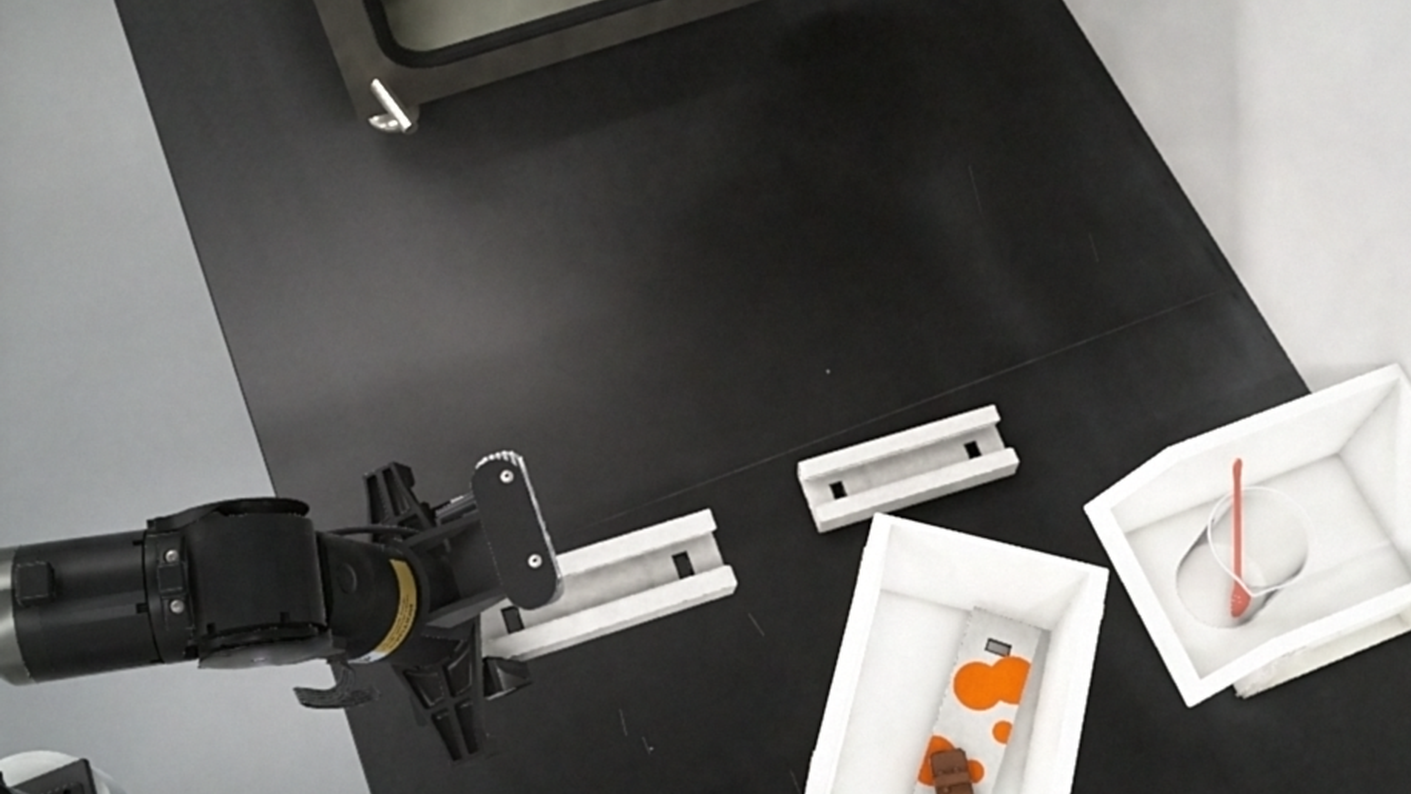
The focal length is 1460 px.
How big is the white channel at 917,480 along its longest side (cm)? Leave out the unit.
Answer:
15.0
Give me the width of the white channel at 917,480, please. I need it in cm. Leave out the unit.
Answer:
5.2
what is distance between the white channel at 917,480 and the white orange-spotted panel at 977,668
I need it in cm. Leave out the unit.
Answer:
14.3
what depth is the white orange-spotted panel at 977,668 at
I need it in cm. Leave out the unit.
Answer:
97.6
